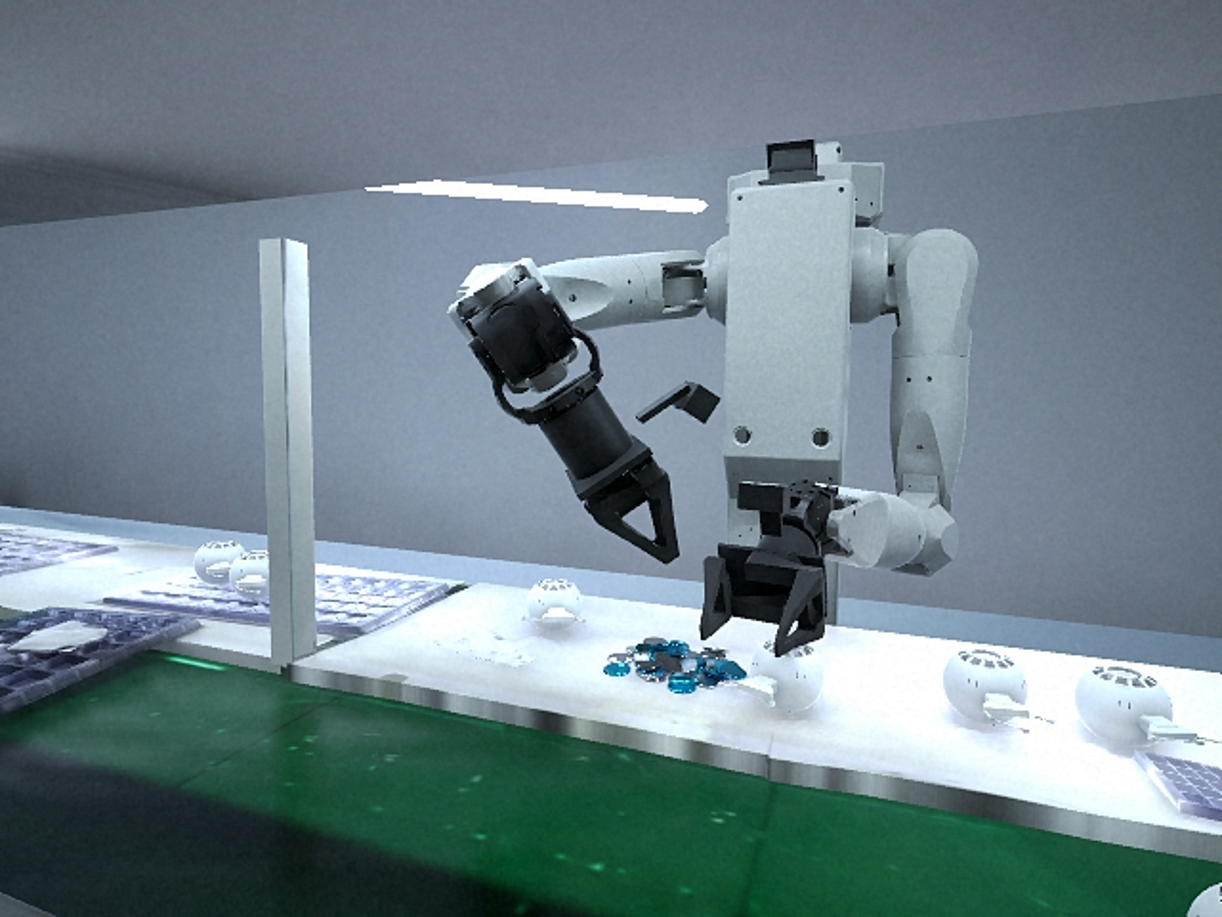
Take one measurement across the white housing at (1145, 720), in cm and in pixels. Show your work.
Real size ≈ 5.2 cm
Opposite edges: (1137, 746), (1158, 683)
Apparent size = √((1158 - 1137)² + (746 - 683)²) = 66 px
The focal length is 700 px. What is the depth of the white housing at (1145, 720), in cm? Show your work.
Distance = focal length · real size / apparent size = 700 · 5.2 / 66 = 55.2 cm
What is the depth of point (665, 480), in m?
0.546
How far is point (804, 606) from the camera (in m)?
0.601
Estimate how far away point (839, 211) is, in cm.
103.8
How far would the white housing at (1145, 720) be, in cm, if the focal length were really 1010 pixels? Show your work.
Distance = focal length · real size / apparent size = 1010 · 5.2 / 66 = 79.6 cm
